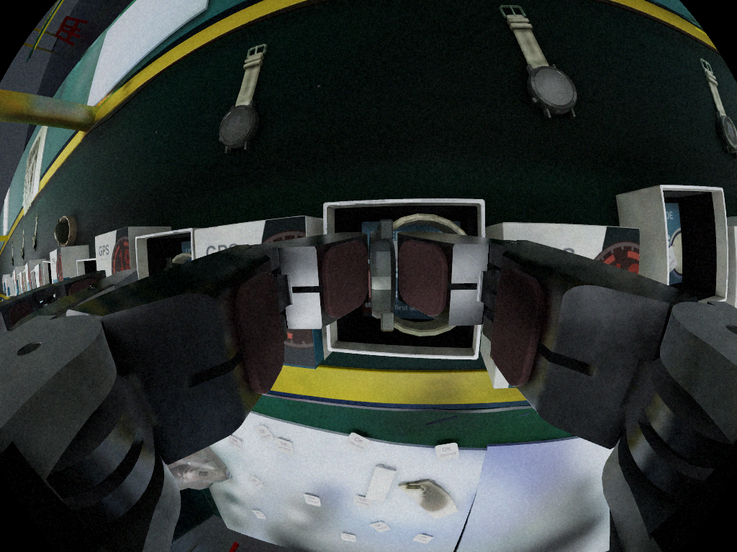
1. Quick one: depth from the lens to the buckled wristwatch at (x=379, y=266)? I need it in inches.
5 in
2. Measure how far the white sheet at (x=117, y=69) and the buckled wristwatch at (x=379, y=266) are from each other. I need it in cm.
62 cm
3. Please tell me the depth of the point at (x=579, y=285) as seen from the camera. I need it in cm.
5 cm
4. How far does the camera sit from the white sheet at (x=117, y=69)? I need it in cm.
28 cm
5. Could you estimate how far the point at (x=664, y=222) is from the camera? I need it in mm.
116 mm
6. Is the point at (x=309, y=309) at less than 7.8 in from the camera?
yep
